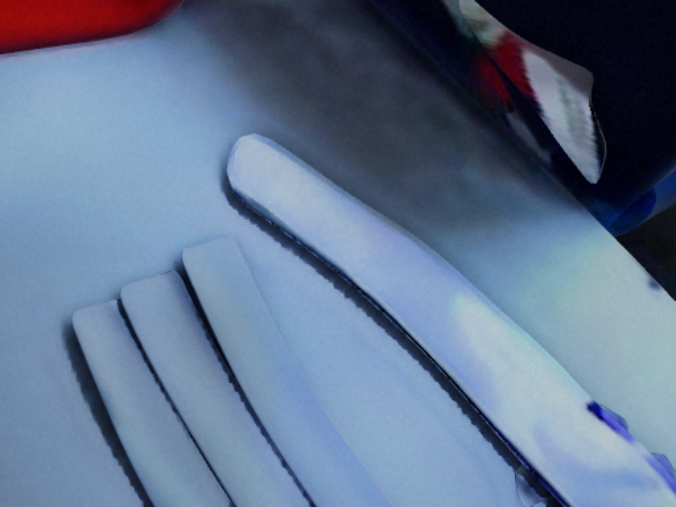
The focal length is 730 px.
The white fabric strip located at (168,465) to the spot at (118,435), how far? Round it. 3 centimetres
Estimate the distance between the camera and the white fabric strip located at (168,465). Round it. 41 centimetres
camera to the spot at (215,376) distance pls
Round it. 44 centimetres
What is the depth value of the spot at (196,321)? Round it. 46 centimetres
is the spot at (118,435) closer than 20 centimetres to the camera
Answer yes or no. no
